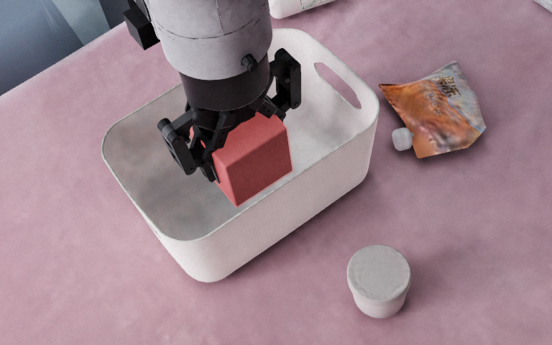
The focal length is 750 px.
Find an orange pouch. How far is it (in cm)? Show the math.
Position in the image: (432, 104)
Edge pixels: (404, 122), (477, 98)
Apparent span = sqrt((477 - 404)^2 + (122 - 98)^2) = 77 px
True span ≈ 8.0 cm
Depth = focal length * true span / apparent span = 750 * 8.0 / 77 = 77.9 cm
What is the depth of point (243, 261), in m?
0.722
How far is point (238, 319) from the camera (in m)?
0.708
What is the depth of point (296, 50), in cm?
78.3
